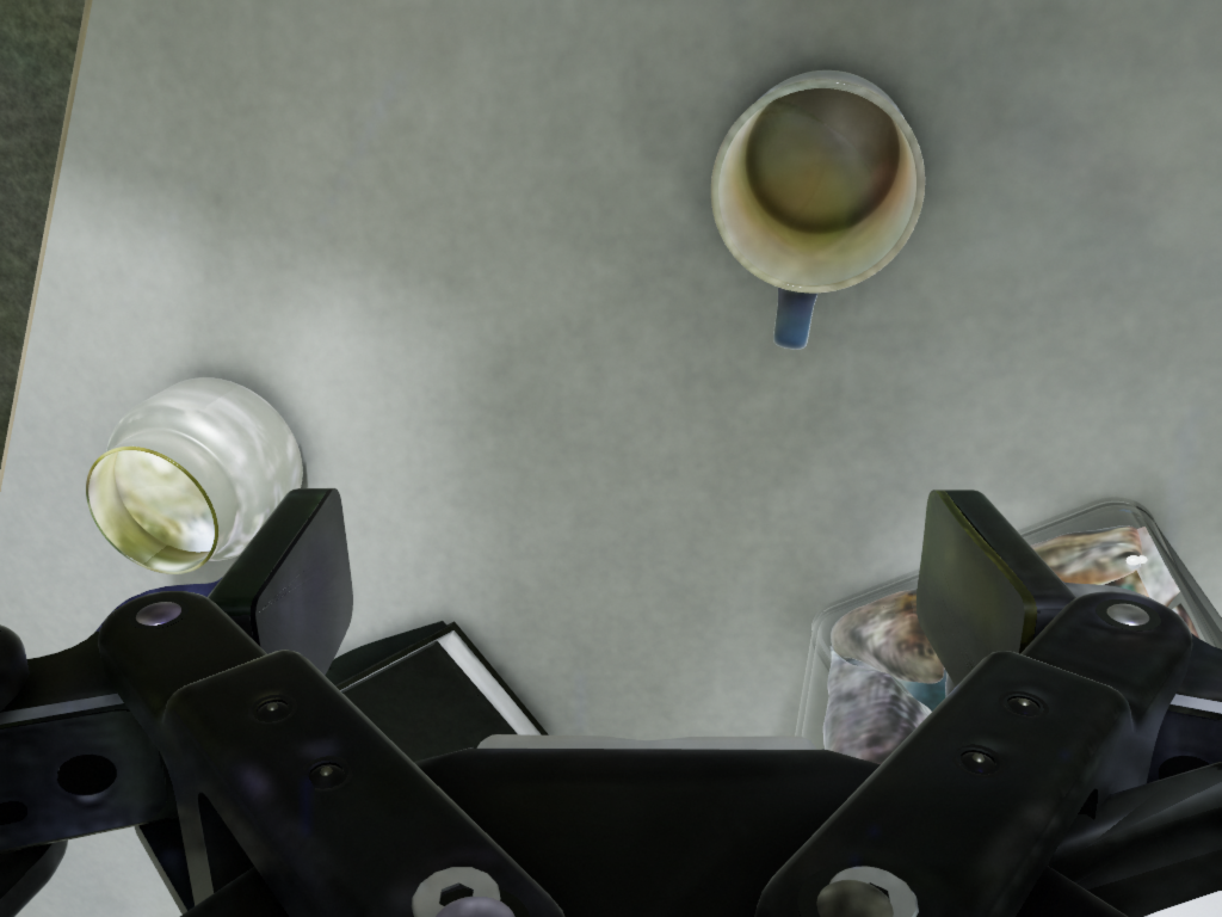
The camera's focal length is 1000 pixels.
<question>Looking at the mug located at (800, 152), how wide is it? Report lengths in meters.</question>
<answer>Roughly 0.062 meters.</answer>
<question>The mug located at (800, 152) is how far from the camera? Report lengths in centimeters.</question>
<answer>Roughly 34.4 centimeters.</answer>
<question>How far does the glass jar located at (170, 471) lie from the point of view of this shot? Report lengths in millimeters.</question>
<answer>Roughly 421 millimeters.</answer>
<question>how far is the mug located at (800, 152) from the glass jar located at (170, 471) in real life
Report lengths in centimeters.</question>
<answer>Roughly 28.6 centimeters.</answer>
